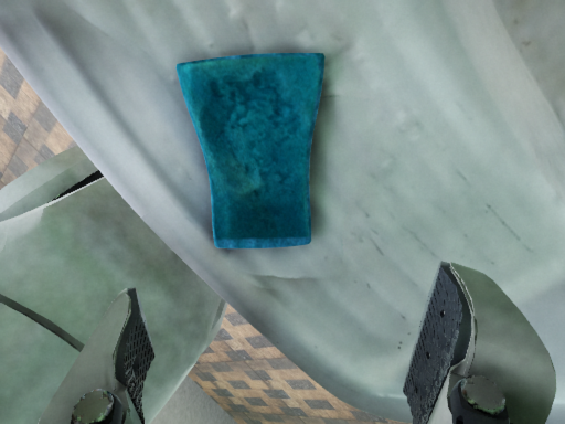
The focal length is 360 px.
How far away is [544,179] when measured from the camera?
0.244m

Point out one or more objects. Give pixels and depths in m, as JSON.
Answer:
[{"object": "blue sponge", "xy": [276, 120], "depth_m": 0.200}]

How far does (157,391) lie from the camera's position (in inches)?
10.81

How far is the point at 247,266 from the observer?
0.252 metres

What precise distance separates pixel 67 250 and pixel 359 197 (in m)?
0.199

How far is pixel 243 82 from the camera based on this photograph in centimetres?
19.2

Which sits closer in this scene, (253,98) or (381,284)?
(253,98)

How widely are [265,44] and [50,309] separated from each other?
21.1 centimetres

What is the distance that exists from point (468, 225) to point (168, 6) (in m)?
0.228

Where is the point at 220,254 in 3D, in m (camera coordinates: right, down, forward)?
(-0.043, 0.030, 0.248)

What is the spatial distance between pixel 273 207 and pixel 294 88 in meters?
0.070

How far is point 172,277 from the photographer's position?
0.290m

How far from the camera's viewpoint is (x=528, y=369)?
74 millimetres

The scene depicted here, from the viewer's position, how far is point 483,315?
0.080 metres

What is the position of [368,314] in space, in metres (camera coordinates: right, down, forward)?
(0.063, 0.075, 0.261)

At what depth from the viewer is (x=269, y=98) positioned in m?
0.196

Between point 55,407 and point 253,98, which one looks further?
point 253,98

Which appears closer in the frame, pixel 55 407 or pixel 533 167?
pixel 55 407
